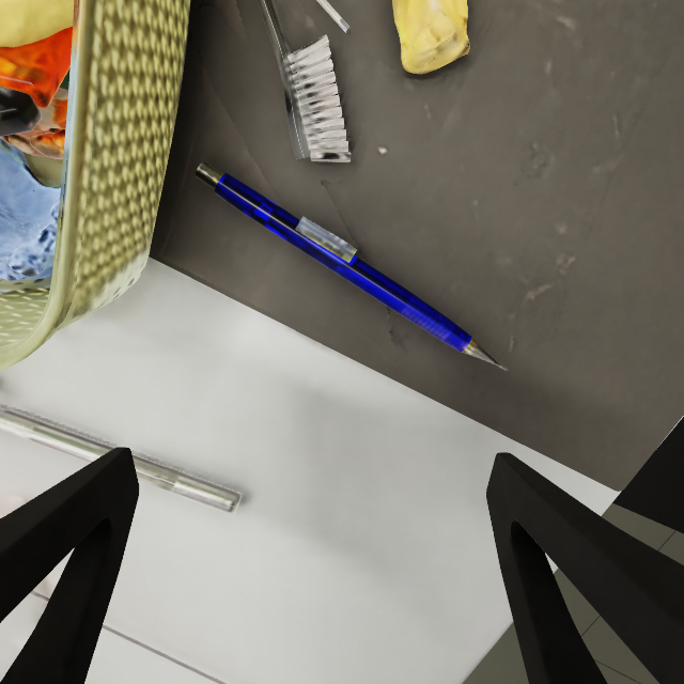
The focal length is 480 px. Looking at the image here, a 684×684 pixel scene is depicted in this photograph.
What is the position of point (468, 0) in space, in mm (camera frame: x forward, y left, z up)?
(168, -44, 118)

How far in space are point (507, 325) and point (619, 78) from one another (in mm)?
95

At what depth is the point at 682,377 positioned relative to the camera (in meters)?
0.197

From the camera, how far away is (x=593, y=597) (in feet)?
0.239

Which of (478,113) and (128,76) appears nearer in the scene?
(128,76)

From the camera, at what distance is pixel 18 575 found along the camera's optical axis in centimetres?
7.0

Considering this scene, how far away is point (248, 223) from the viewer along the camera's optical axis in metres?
0.193

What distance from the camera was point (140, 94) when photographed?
5.19 inches

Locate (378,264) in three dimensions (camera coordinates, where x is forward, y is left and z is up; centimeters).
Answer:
(19.4, -1.5, 3.1)

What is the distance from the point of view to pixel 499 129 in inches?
6.99

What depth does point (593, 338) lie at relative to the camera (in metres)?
0.195

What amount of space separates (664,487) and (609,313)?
718mm

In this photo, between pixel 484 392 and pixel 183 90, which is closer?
pixel 183 90

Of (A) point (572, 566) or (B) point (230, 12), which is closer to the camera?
(A) point (572, 566)

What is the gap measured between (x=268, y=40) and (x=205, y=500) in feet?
0.620

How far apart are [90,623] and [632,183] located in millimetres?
210

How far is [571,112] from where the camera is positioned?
6.86 inches
